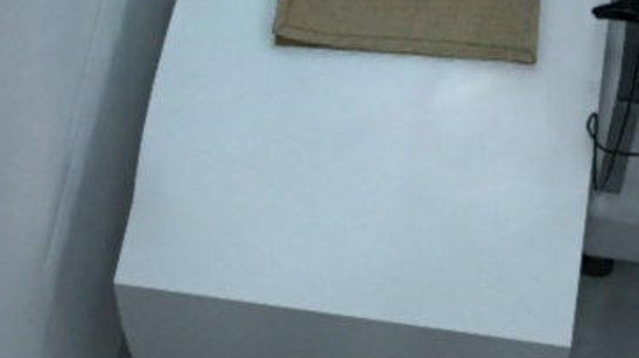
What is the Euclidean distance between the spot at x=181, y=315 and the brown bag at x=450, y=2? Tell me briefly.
approx 2.0 feet
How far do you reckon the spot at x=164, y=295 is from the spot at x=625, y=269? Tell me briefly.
Approximately 3.6 feet.
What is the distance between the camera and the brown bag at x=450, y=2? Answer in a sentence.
It's about 9.6 feet away.
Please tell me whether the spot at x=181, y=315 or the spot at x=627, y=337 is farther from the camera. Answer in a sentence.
The spot at x=627, y=337 is farther.
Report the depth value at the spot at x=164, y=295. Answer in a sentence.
I'd estimate 9.1 feet.
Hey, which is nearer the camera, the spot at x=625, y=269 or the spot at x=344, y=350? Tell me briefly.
Should be the spot at x=344, y=350.
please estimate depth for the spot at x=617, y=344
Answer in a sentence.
I'd say 11.4 feet.
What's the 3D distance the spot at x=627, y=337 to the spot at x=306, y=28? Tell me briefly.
Straight line: 3.1 feet.
